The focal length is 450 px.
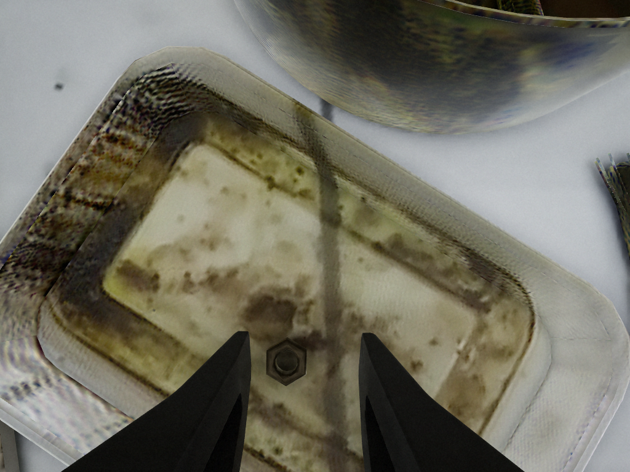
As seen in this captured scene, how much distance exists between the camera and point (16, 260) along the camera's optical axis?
5.37 inches

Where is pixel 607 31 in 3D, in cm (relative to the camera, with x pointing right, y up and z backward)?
(5.3, 3.7, -8.2)

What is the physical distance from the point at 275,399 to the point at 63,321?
0.075m

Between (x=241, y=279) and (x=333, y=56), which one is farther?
(x=241, y=279)

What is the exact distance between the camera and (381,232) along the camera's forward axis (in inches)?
6.10

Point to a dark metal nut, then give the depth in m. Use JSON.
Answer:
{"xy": [285, 345], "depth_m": 0.144}

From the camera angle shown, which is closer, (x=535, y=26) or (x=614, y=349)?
(x=535, y=26)

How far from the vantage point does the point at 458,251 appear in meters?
0.149

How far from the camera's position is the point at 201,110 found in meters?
0.158

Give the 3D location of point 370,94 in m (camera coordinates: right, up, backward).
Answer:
(0.016, 0.042, -0.134)

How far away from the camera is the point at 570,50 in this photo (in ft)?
0.295

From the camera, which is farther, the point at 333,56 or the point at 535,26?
the point at 333,56

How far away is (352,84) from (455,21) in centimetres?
5.1

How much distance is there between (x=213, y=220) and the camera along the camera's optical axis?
0.508 ft

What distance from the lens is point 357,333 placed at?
0.497 feet

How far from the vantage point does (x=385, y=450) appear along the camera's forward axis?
0.096 m

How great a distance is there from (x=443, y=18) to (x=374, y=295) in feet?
0.301

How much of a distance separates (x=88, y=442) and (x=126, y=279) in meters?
0.050
